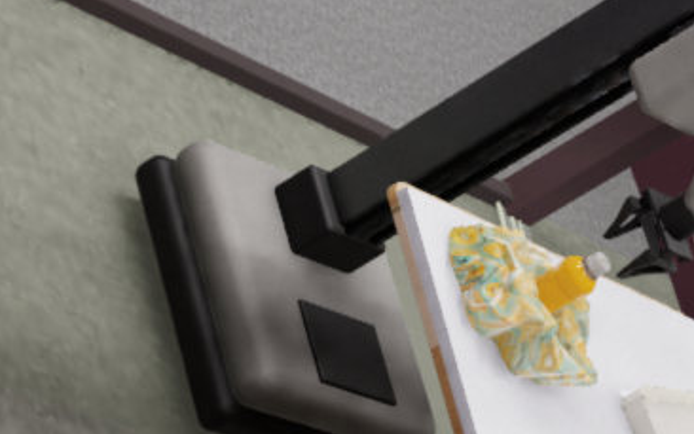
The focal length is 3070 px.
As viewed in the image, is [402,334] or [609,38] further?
[402,334]

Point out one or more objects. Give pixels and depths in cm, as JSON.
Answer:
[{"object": "crumpled patterned bag", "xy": [495, 258], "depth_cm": 424.3}]

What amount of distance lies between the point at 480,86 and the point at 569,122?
15.1 centimetres

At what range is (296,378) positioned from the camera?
4758 millimetres

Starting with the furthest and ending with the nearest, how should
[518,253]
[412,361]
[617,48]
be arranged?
[412,361], [617,48], [518,253]

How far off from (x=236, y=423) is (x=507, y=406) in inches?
26.79

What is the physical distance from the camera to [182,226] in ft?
16.025

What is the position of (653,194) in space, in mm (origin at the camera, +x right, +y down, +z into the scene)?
(422, -31, 4239)

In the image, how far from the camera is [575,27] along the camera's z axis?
4733mm

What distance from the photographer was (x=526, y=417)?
4227mm

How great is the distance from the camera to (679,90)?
4.555 metres

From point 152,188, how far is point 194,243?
12.6 centimetres

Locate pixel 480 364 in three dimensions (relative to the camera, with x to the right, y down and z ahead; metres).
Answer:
(0.182, 0.202, 4.197)

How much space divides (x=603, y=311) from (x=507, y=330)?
1.329ft

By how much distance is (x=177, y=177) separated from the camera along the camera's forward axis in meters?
4.920

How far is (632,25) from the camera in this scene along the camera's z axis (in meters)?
4.669

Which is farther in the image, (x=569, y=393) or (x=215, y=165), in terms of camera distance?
(x=215, y=165)

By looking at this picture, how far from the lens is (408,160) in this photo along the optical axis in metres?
4.870
